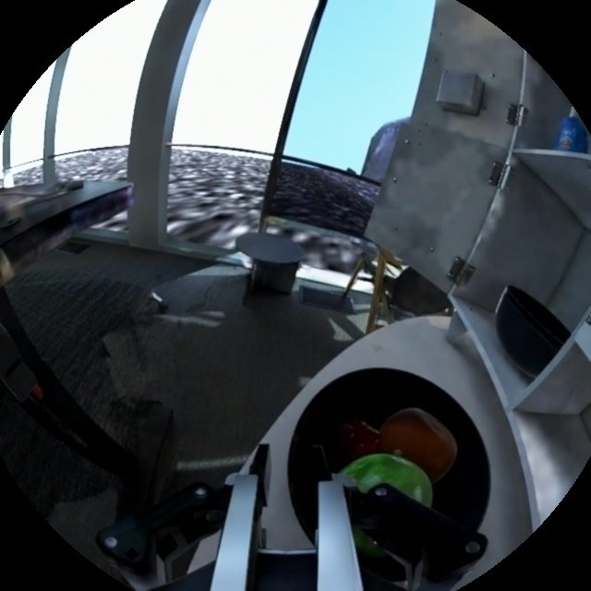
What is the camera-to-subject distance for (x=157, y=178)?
1.420 meters

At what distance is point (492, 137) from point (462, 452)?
46.8 centimetres

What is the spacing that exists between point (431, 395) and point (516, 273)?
343mm

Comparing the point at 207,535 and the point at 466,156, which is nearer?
the point at 207,535

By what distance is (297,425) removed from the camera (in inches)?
5.02

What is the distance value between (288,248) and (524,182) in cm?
134.8

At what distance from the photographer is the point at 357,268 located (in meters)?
1.634

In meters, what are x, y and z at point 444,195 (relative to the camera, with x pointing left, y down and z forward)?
(-0.278, -0.187, 0.342)

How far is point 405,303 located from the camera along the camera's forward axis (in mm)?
1284

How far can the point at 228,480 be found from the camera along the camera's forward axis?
0.084m

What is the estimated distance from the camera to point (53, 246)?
0.102m

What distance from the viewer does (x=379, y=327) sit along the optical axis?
1308mm

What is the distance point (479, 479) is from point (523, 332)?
0.195 meters

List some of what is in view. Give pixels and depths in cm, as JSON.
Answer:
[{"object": "side table", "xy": [272, 260], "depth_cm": 129.7}, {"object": "black bowl", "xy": [522, 333], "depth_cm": 19.2}]

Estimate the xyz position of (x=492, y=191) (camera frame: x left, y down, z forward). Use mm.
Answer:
(-330, -174, 260)

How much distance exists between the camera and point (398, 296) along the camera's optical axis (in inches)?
48.97

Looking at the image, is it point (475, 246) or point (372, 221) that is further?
point (372, 221)

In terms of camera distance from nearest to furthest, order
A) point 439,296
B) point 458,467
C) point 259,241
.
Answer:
1. point 458,467
2. point 439,296
3. point 259,241
